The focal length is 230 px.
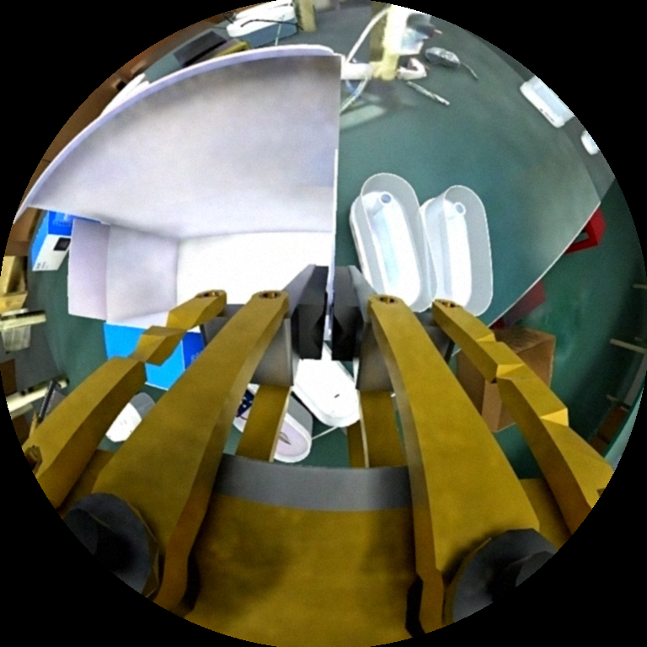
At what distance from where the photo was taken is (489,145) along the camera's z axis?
27.1cm

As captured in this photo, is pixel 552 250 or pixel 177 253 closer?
pixel 177 253

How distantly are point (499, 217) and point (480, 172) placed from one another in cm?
9.6

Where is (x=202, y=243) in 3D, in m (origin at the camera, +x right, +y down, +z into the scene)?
(-0.137, -0.090, 0.220)

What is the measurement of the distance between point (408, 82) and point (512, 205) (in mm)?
337

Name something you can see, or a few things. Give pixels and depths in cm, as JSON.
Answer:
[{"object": "translucent white container", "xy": [387, 195], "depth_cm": 23.7}]

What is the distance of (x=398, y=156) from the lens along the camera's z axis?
11.56 inches

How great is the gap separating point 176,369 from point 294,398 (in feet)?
0.65

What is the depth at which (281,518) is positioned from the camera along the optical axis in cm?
1.5

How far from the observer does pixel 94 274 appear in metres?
0.11

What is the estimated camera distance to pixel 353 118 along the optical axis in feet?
0.93

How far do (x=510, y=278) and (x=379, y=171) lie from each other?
1.019 feet

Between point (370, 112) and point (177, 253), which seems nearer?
point (177, 253)

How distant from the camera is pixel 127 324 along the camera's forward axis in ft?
0.42

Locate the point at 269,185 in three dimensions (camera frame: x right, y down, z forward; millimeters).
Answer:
(-30, -76, 106)

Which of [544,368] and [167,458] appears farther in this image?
[544,368]

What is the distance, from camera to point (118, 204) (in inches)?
3.53

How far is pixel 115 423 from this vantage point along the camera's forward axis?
0.30 metres
